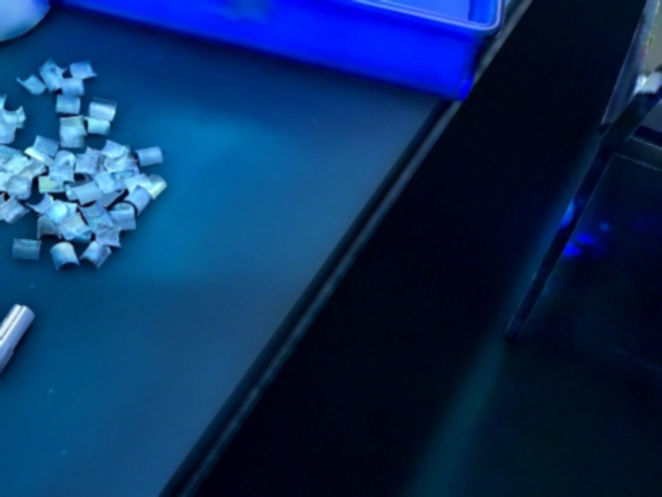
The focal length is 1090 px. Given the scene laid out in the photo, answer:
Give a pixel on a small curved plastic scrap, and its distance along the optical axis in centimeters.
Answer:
(74, 223), 54.5 centimeters

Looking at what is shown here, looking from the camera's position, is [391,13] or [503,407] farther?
[503,407]

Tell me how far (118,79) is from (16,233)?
129 mm

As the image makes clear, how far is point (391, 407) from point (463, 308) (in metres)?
0.192

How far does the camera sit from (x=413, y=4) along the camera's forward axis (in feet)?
2.372

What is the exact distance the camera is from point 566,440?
4.318 feet

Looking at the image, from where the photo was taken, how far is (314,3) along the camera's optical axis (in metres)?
0.631

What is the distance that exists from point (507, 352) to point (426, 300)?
0.406 ft

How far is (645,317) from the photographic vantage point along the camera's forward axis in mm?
1470

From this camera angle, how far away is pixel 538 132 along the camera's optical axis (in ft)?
5.515

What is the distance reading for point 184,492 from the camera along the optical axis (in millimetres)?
479

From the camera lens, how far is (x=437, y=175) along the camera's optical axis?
157.8 centimetres

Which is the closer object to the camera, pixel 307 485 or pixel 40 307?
pixel 40 307

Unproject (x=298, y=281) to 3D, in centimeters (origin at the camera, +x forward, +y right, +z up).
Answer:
(55.5, -1.7, -1.7)

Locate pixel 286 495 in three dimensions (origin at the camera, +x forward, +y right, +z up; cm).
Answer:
(120.2, -4.9, -27.1)

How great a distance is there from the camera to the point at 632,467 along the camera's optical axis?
1308 millimetres

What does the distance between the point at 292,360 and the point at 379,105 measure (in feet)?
2.313

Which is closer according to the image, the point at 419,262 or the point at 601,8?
the point at 419,262
